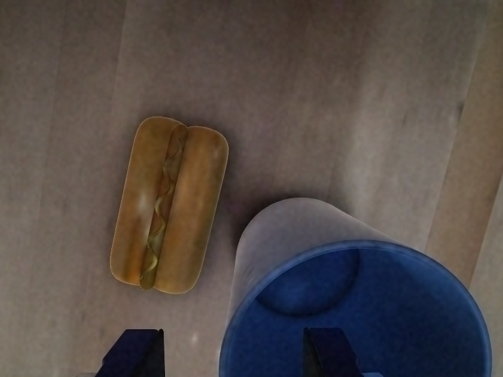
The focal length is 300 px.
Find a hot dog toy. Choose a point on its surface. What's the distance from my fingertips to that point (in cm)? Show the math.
Where the fingertips would meet: pixel (233, 353), depth ~ 9.5 cm
Hot dog toy: pixel (185, 160), depth ~ 15.2 cm
Ahead = object depth - fingertip depth = 15.2 - 9.5 = 5.7 cm
Right of the fingertips ~ -2.8 cm
Down from the fingertips ~ -6.7 cm
Total distance = sqrt(ahead**2 + right**2 + down**2) = sqrt(5.7**2 + (-2.8)**2 + (-6.7)**2) = 9.2 cm
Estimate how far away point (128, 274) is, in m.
0.159
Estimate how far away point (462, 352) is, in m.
0.096
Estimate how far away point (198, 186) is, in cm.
15.4
